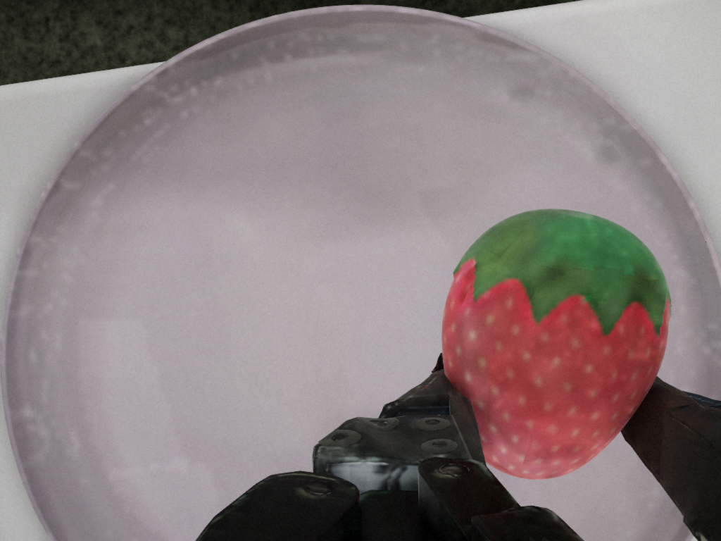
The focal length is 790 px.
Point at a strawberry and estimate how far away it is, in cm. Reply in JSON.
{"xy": [564, 353], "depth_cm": 15.7}
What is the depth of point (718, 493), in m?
0.13
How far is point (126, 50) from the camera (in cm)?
87.1
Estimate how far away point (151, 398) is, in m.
0.31
